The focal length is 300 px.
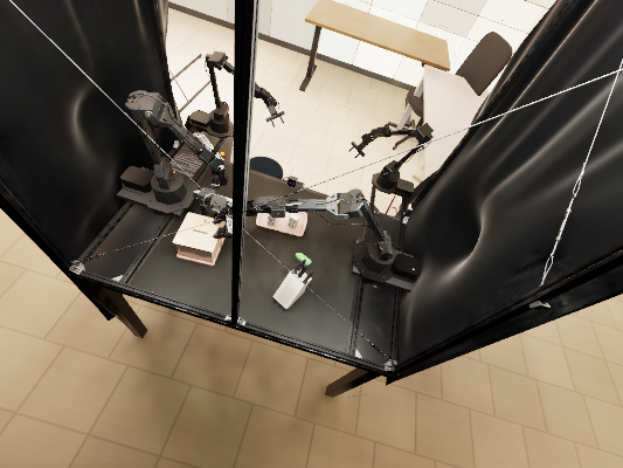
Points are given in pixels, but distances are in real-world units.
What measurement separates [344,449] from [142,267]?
136.8 cm

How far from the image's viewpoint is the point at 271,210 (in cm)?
98.1

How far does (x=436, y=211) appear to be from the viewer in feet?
4.012

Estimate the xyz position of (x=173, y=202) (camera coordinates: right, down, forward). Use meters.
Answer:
(-0.581, -0.130, 1.238)

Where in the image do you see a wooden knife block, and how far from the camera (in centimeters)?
(290, 283), 108.2 centimeters

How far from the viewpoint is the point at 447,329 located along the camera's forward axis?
87.1 centimetres

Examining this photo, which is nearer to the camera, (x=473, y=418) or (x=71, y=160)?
(x=71, y=160)

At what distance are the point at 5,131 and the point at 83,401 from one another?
1.356 metres

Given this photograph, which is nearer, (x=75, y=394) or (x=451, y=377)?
(x=75, y=394)

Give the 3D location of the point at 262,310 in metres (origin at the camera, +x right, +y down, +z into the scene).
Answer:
(-0.185, 0.286, 1.108)

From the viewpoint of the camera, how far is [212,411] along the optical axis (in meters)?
1.526

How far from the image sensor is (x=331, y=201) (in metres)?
0.998

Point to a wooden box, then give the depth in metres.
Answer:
(205, 253), 1.106 metres

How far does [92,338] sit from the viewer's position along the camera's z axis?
159.1 cm

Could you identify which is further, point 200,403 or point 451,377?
point 451,377

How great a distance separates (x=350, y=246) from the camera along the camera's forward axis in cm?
136.9

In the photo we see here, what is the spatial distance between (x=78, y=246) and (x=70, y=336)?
86.1cm

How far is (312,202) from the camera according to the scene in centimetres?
100.5

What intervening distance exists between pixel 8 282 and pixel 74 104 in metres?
1.430
